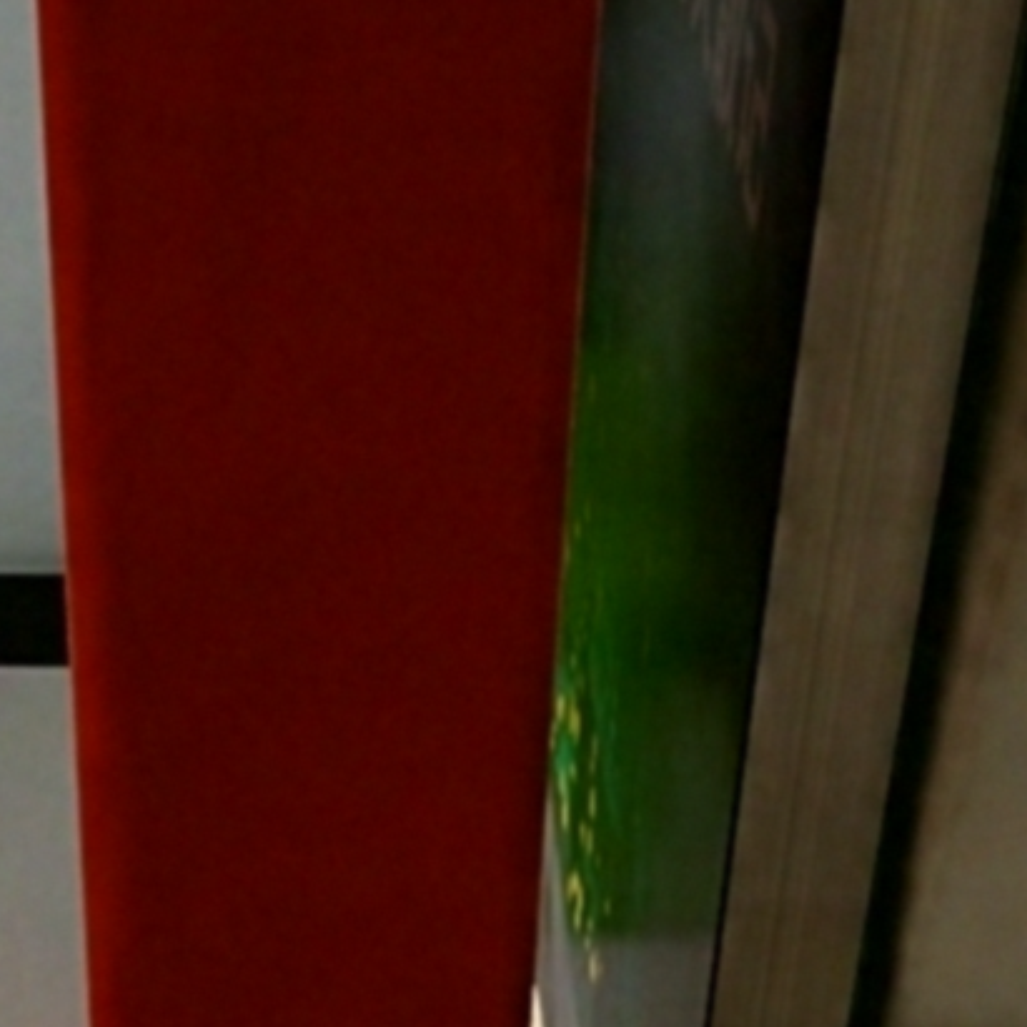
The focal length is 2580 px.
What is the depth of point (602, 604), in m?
0.238
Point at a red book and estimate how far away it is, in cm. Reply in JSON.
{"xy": [381, 201], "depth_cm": 10.7}
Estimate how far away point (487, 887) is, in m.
0.126
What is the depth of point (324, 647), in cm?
11.9
